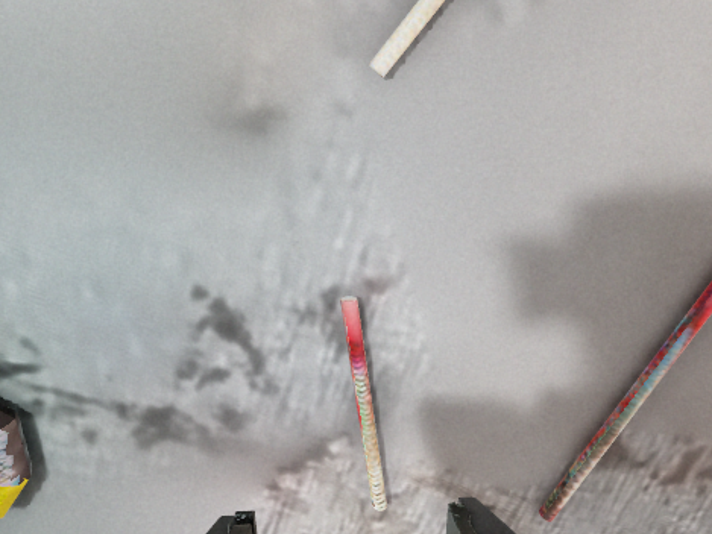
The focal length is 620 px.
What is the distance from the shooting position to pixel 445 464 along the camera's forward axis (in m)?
0.21

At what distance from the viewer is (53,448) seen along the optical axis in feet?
0.66

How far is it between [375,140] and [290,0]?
41mm

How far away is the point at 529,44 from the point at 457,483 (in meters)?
0.14

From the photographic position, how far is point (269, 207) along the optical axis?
176 mm

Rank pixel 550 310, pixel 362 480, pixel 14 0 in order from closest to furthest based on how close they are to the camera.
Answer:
pixel 14 0, pixel 550 310, pixel 362 480

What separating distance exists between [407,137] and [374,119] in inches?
0.41

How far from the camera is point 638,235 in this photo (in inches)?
7.27

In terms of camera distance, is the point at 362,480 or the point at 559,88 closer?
the point at 559,88

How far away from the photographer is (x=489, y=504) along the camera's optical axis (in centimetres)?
21.9

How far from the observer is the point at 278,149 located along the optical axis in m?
0.17

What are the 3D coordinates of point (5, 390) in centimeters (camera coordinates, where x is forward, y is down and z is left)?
(19.3, 3.9, 11.1)

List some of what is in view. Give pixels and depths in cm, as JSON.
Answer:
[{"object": "thin stick", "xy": [346, 302], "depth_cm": 18.2}, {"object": "loose stick", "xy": [415, 17], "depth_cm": 15.5}]

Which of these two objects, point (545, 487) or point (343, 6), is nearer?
point (343, 6)

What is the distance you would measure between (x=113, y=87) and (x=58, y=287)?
6.1 cm

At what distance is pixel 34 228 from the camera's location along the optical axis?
174mm

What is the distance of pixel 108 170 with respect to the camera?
17.0cm

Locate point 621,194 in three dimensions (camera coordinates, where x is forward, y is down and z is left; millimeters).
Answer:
(180, -20, -76)
